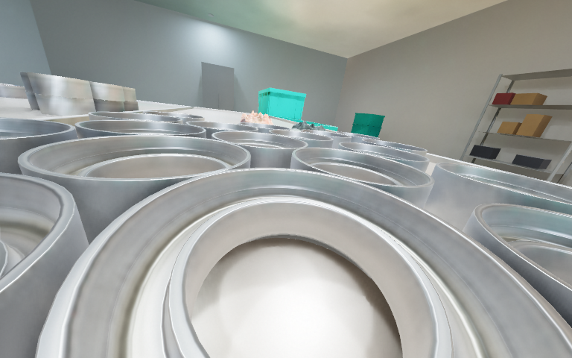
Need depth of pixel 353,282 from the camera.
The estimated depth of pixel 353,282 from the camera is 6.3 centimetres.
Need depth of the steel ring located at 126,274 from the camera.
The estimated depth of the steel ring located at 126,274 from the camera is 2.9 centimetres.
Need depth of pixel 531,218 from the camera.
The estimated depth of pixel 531,218 from the camera is 6.1 centimetres.
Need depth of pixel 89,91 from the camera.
The estimated depth of pixel 89,91 from the camera is 34.0 centimetres.
